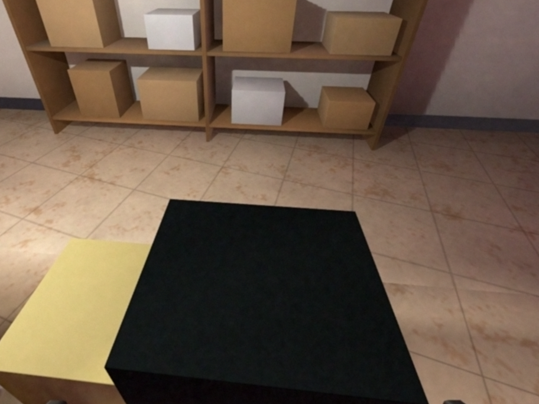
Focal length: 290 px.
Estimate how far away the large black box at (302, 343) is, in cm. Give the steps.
Physical size ≈ 43.8 cm
Edges: (118, 331), (408, 351)
Size in pixels = sqrt((408 - 118)^2 + (351 - 331)^2) = 291 px
Depth = focal length * physical size / size in pixels = 290 * 43.8 / 291 = 43.6 cm
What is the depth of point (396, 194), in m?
1.66
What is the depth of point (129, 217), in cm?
150.4
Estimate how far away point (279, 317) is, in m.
0.46
